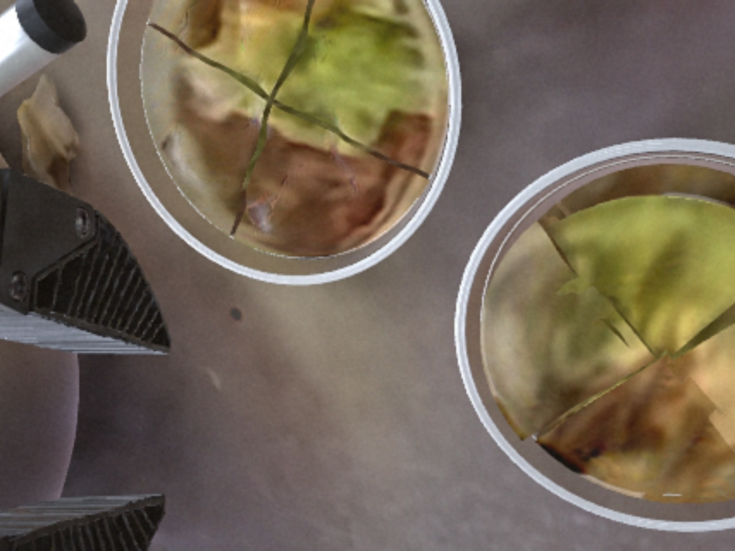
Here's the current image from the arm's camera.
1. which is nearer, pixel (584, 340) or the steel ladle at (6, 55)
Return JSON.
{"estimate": "steel ladle at (6, 55)"}
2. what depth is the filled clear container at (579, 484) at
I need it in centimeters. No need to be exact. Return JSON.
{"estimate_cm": 30}
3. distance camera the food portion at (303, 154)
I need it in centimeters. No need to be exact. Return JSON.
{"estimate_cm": 30}
